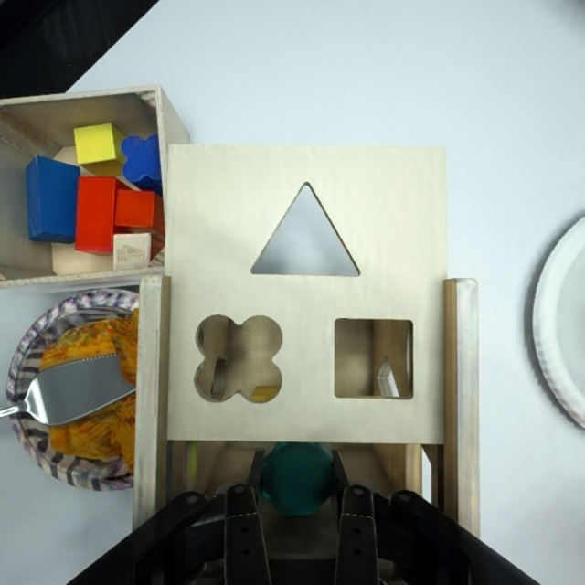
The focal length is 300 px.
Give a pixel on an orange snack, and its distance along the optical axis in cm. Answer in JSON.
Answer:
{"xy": [50, 356], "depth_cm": 23.9}

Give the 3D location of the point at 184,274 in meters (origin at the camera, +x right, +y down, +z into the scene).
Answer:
(-0.048, -0.008, 0.135)

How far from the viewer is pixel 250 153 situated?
5.42 inches

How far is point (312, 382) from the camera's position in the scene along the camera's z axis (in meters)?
0.132

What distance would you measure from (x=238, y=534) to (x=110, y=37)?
147.1 centimetres

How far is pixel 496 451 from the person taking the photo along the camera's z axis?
258 millimetres

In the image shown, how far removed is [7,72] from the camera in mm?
1038

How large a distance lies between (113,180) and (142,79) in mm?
112

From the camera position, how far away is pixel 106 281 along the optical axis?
0.229m

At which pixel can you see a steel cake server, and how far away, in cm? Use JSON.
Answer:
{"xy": [90, 383], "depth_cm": 23.9}

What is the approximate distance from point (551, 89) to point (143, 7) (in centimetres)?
133.9

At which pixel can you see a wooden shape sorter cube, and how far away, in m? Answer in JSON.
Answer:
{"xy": [273, 326], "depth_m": 0.250}

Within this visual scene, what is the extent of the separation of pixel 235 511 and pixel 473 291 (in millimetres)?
126

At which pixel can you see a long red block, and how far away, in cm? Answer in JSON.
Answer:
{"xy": [95, 198], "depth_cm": 23.5}

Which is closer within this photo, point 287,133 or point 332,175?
point 332,175

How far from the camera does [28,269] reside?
236mm

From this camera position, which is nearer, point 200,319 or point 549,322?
point 200,319

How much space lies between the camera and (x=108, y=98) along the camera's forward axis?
213 millimetres

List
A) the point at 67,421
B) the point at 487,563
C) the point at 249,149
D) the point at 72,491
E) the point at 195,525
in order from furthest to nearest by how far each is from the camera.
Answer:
the point at 72,491 → the point at 67,421 → the point at 249,149 → the point at 195,525 → the point at 487,563

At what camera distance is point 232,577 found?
8.1cm

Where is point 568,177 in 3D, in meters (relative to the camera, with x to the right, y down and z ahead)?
(0.243, -0.101, 0.267)
